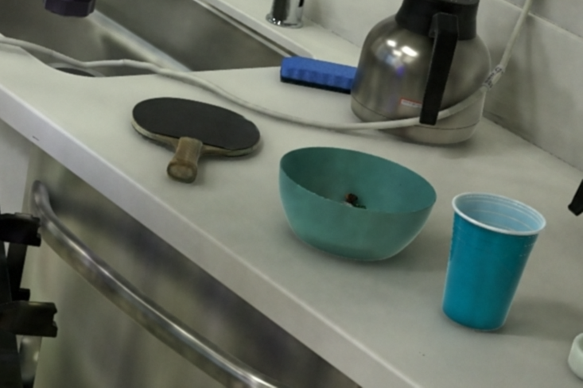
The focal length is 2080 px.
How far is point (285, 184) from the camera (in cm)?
216.5
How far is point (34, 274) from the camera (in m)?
2.43
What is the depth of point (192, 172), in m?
2.27
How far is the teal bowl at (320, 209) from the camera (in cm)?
214.8
